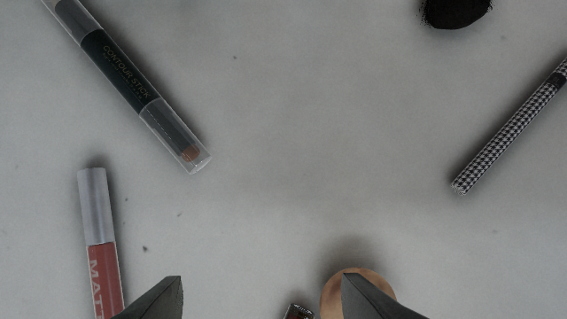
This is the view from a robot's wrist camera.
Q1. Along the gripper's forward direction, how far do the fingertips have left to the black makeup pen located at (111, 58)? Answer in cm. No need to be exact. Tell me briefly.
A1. About 13 cm, forward only.

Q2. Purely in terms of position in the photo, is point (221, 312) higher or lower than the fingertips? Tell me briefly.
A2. In the photo, point (221, 312) appears lower than the fingertips.

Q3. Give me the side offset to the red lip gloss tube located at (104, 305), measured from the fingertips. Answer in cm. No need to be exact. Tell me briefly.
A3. 8 cm to the left.

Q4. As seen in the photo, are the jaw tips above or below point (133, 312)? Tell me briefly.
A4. In the photo, the jaw tips are above point (133, 312).

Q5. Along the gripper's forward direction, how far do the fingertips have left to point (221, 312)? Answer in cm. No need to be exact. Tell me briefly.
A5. Close to 4 cm.

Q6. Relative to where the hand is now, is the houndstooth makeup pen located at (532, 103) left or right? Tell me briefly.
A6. Confirmed: right.

